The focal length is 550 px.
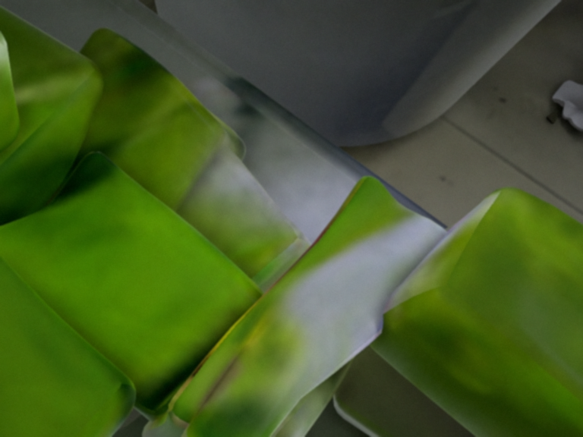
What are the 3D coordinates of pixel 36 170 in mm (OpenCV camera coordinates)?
(-106, -20, 231)

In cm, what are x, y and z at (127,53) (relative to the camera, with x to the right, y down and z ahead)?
(-7.1, -7.2, 24.1)

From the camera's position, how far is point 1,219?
0.232m

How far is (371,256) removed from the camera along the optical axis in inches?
7.34

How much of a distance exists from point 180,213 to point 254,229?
36 mm

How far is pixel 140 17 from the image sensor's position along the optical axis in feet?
1.100

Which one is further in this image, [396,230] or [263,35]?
[263,35]

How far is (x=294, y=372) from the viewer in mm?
163

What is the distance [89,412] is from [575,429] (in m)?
0.142

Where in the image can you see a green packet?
[231, 401]

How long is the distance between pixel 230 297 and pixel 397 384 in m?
0.083

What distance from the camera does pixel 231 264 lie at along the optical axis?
0.217 m

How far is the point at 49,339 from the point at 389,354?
0.364ft

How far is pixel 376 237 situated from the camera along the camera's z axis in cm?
19.2

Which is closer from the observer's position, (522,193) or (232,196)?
(522,193)

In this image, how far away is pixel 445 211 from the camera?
447 millimetres

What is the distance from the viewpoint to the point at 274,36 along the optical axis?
12.62 inches

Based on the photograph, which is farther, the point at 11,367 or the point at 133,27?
the point at 133,27
